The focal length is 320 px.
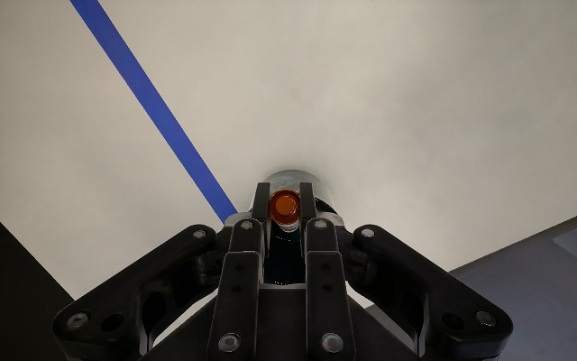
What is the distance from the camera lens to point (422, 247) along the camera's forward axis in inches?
16.05

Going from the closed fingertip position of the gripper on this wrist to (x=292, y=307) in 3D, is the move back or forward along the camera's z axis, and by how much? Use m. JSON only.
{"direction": "back", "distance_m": 0.080}

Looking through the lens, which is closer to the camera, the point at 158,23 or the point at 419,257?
the point at 419,257

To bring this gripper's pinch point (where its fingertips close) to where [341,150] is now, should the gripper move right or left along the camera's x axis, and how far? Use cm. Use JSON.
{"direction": "right", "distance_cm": 6.2}

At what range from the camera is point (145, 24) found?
0.321 metres

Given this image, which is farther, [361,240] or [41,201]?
[41,201]

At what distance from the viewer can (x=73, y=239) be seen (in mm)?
402

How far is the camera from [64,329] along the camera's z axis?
89 mm

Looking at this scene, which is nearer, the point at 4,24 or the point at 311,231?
the point at 311,231

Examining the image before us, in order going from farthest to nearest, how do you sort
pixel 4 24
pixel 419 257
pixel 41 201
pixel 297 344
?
1. pixel 41 201
2. pixel 4 24
3. pixel 419 257
4. pixel 297 344

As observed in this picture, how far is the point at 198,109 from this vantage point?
0.349 metres

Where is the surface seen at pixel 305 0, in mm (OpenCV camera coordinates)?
(16, -175, 314)

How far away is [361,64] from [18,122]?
1.234 feet

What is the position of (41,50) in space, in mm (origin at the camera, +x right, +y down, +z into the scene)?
(-252, -133, 328)

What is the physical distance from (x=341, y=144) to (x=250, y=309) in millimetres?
292

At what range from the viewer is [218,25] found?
0.322 metres

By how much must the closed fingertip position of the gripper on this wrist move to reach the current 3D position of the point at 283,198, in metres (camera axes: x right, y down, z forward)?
(-0.001, -0.001, -0.017)

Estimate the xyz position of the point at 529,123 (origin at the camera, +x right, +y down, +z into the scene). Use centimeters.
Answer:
(26.6, -6.3, 35.5)

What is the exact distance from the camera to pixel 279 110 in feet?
1.147

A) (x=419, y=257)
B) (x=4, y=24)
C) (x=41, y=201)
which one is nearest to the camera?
(x=419, y=257)

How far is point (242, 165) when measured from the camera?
1.215 ft

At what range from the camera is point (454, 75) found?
338 millimetres

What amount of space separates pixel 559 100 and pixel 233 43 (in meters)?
0.352

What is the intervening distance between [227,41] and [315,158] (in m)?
0.153

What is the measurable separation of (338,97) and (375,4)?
9.4 cm

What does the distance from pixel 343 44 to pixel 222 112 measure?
0.144 meters

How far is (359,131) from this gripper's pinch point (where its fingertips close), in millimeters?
207
